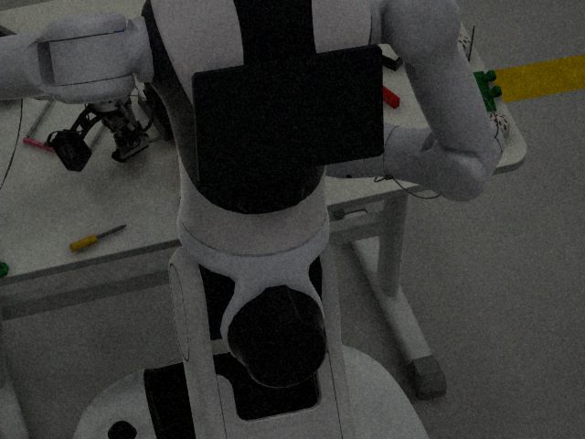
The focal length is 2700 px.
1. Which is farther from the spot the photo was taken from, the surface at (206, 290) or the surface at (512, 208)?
The surface at (512, 208).
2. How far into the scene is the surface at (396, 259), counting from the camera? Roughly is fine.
5.0 metres.
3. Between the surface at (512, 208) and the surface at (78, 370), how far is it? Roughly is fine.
0.9 metres.
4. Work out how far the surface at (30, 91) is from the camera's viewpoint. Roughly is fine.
3.9 metres.
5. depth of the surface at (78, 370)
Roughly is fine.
5.0 metres.
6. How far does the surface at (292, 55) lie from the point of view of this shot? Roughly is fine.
3.8 metres.
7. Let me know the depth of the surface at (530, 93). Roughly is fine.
5.6 metres.
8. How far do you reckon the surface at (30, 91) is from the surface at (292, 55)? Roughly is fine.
0.4 metres.
